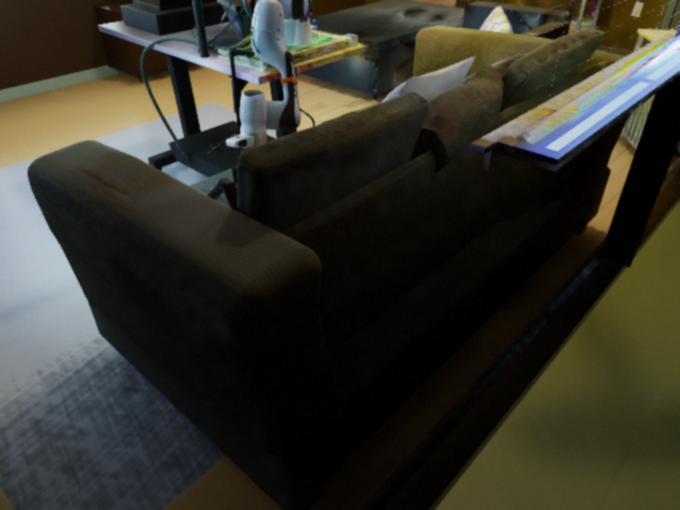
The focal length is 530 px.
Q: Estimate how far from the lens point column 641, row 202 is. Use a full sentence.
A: From the viewpoint of this photo, point column 641, row 202 is 2.16m away.
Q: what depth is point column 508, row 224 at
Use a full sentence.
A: The distance from the camera to point column 508, row 224 comes out to 1.95m.
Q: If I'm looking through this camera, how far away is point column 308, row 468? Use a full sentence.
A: The z-distance from the camera to point column 308, row 468 is 1.29m.
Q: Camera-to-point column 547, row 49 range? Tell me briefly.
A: The camera is separated from point column 547, row 49 by 1.80m.
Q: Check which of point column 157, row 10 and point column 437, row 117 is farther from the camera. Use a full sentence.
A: Between point column 437, row 117 and point column 157, row 10, the one that lies farther from the camera is point column 157, row 10.
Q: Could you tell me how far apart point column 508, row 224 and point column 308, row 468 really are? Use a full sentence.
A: Measured point to point, point column 508, row 224 and point column 308, row 468 are 1.14m apart.
